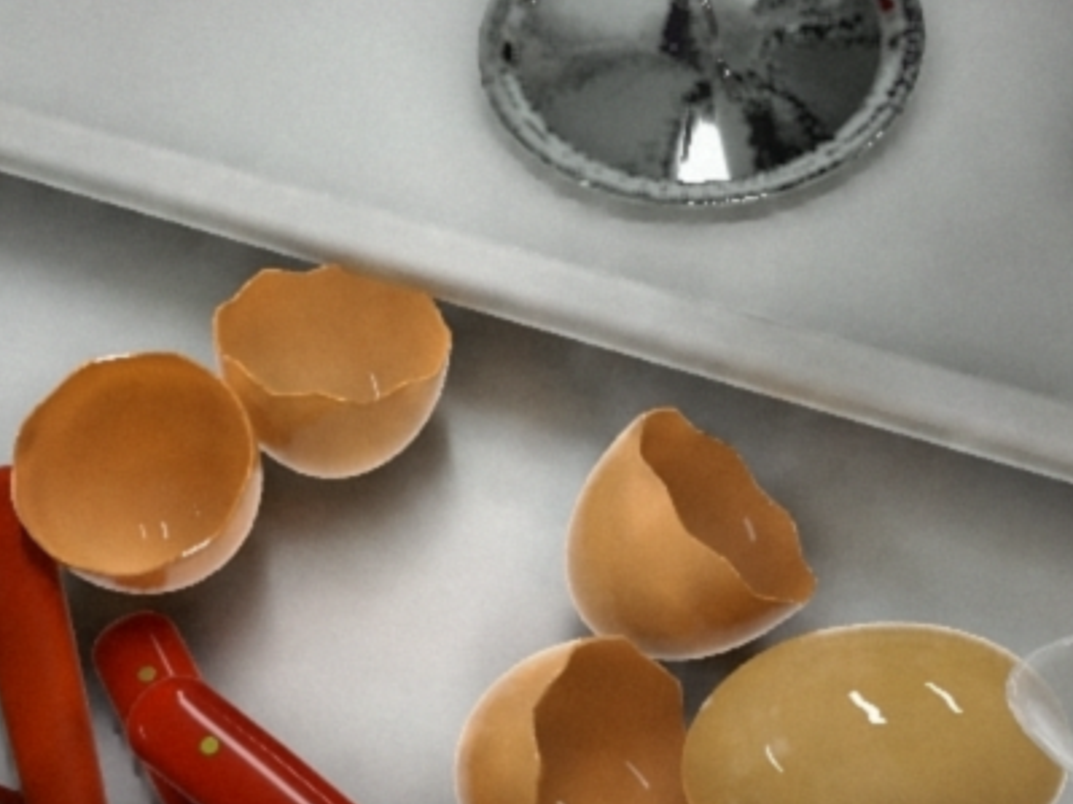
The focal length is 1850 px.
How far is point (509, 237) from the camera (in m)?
0.392
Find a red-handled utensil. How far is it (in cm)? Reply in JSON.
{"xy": [160, 724], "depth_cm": 30.5}
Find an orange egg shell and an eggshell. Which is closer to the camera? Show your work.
Orange egg shell: at (638, 547), depth ≈ 31.0 cm
Eggshell: at (114, 514), depth ≈ 36.0 cm
Comparison: 31.0 < 36.0
Closer: orange egg shell
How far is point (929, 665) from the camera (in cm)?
29.2
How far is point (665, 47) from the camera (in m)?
0.412
